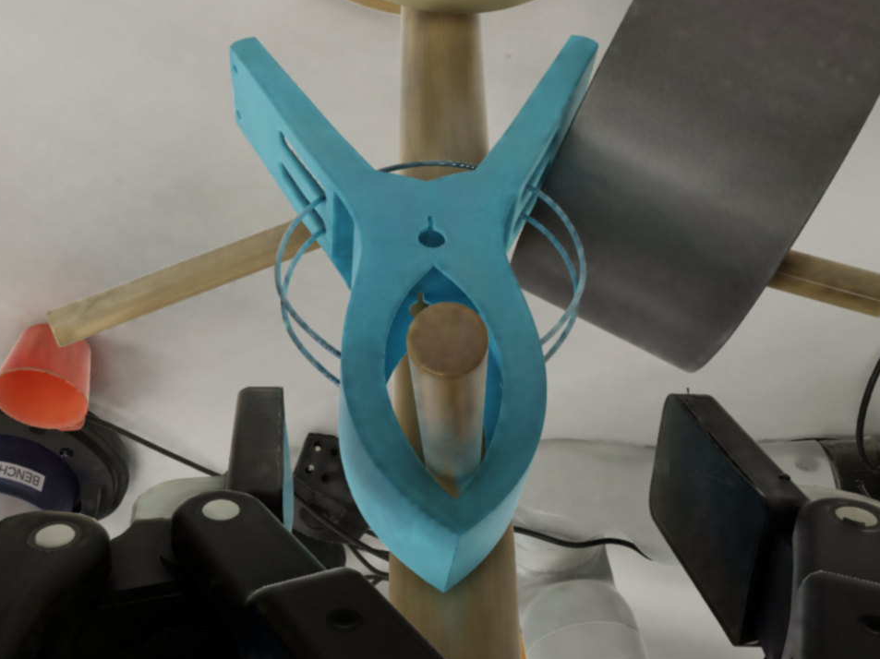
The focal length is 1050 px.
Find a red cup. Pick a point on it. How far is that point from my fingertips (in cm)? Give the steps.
Where the fingertips would meet: at (459, 432), depth ≈ 17.2 cm
Red cup: at (22, 386), depth ≈ 65.2 cm
Ahead = object depth − fingertip depth = 65.2 − 17.2 = 48.0 cm
Right of the fingertips ≈ -19.7 cm
Down from the fingertips ≈ -0.2 cm
Total distance = √(ahead² + right² + down²) = √(48.0² + (-19.7)² + (-0.2)²) = 51.9 cm
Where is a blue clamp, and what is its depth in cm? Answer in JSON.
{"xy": [398, 247], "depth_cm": 18.8}
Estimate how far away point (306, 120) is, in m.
0.21
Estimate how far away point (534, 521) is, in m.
0.65
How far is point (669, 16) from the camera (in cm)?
20.4
